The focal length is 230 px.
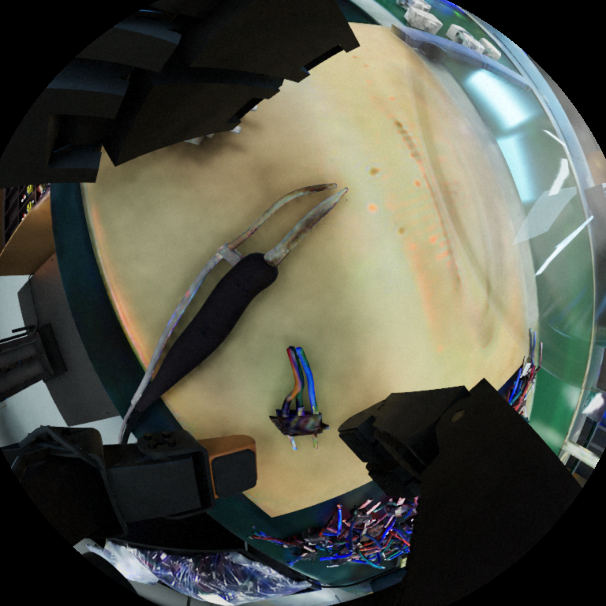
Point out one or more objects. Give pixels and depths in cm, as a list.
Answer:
- black wire connector [286, 418]: 11.9 cm
- cable [132, 424]: 11.2 cm

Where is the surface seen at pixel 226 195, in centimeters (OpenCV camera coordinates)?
(-4.2, -6.0, 11.4)

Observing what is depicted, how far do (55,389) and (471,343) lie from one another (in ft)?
3.503

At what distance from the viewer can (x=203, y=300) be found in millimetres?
118

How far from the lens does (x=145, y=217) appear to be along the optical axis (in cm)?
10.8

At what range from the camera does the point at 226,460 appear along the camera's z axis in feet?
0.250

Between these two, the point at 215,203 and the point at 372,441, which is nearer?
the point at 372,441

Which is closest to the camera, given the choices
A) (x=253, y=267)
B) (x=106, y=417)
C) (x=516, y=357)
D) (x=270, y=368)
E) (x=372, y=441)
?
(x=372, y=441)

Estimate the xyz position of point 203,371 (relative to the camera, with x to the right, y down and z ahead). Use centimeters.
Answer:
(-5.8, 4.0, 12.2)

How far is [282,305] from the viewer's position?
125 millimetres

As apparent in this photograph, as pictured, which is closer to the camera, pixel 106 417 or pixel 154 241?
pixel 154 241

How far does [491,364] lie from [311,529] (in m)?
0.234

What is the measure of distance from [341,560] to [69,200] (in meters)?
0.454

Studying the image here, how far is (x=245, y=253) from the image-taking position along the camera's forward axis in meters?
0.119

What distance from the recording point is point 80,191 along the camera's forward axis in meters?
0.099

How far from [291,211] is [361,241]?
43 millimetres

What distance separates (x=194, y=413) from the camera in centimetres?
12.4

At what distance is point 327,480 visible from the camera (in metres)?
0.143
